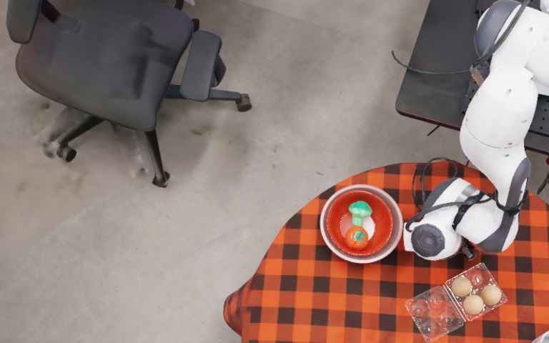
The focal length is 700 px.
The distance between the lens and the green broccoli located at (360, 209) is 1.72 m.
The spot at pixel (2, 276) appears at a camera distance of 2.58 m.
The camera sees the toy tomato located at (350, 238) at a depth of 1.71 m.
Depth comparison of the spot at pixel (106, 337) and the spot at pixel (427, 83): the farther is the spot at pixel (106, 337).
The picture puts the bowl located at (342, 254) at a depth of 1.67 m.
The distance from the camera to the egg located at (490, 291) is 1.62 m.
